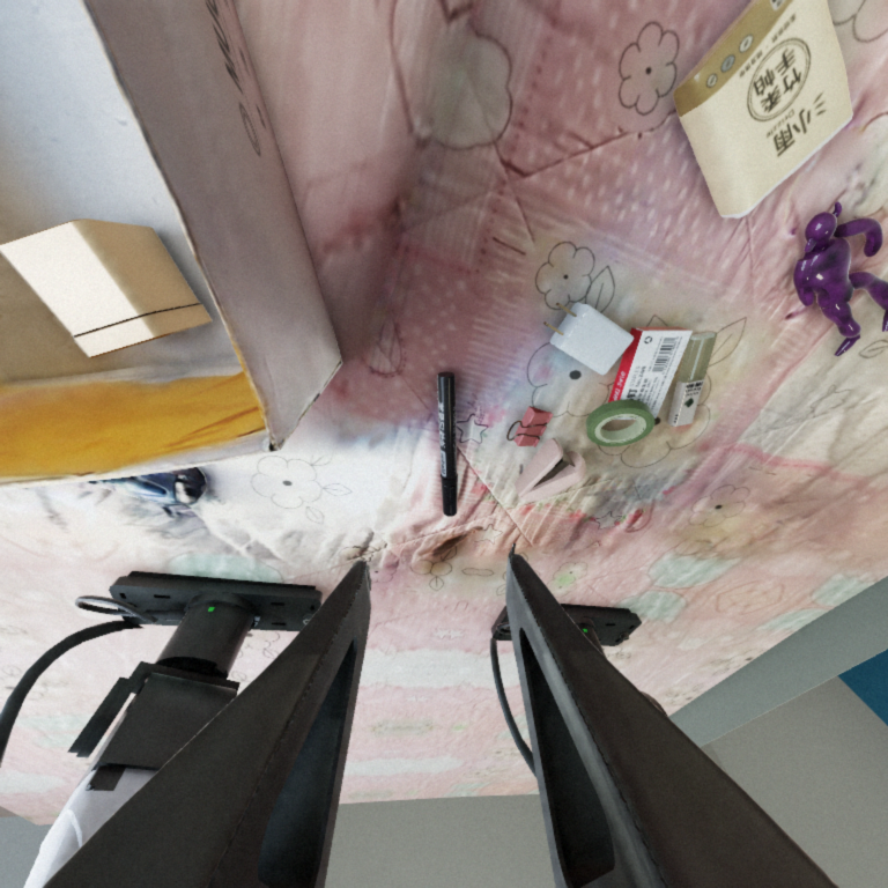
Figure out if the end effector must move up or down in its own image frame to point at the point at column 154, row 748. Reply in plain English.
Answer: Seen from the hand camera, aiming at the point at column 154, row 748 calls for a shift down.
Figure out if the end effector must move up or down in its own image frame to point at the gold box @ column 88, row 287. Reply in plain English.
Answer: Seen from the hand camera, aiming at the gold box @ column 88, row 287 calls for a shift up.
Figure out if the end effector must move up or down in its own image frame to point at the cream tissue pack. Reply in plain English.
Answer: Seen from the hand camera, aiming at the cream tissue pack calls for a shift up.
Figure out if the end effector must move up or down in its own image frame to point at the phone charger. Reply in plain English.
Answer: Seen from the hand camera, aiming at the phone charger calls for a shift up.
Figure out if the end effector must move up or down in its own image frame to point at the point at column 47, row 158. Reply in plain English.
Answer: Seen from the hand camera, aiming at the point at column 47, row 158 calls for a shift up.
Figure out if the end effector must move up or down in its own image frame to point at the point at column 191, row 371. Reply in plain English.
Answer: Seen from the hand camera, aiming at the point at column 191, row 371 calls for a shift up.
